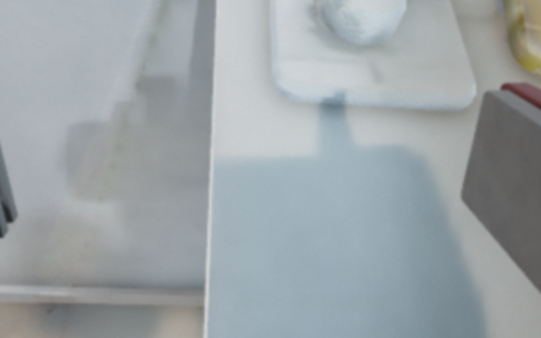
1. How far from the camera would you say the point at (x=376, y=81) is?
15.2 centimeters.
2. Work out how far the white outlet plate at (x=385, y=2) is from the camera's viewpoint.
15.1 centimeters.
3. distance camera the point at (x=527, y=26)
17.1 centimeters.
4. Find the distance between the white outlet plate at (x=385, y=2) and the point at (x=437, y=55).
2.6 centimeters.
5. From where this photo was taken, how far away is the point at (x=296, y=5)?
16.4 centimeters.
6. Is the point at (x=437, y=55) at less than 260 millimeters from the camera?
Yes.
